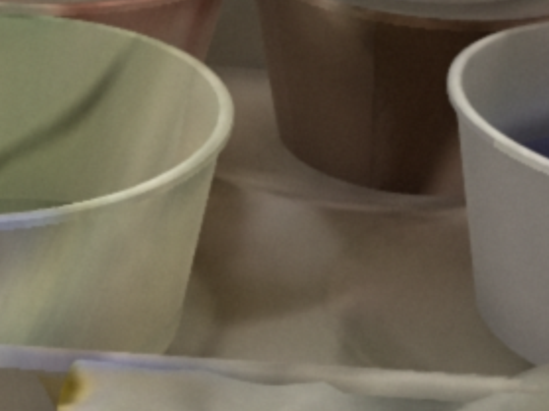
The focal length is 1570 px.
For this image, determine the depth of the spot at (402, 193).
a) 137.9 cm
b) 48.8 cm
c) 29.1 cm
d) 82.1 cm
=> c
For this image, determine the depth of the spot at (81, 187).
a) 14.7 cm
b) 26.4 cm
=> b
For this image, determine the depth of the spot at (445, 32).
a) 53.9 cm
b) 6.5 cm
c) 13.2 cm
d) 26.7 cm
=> d
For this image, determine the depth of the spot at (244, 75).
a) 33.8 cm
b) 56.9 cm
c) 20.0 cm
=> a
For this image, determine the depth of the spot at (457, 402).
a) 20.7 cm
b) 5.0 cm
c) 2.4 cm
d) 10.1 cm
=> a
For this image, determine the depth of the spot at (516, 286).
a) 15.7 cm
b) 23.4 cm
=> b
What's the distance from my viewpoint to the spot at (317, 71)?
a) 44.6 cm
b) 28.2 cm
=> b
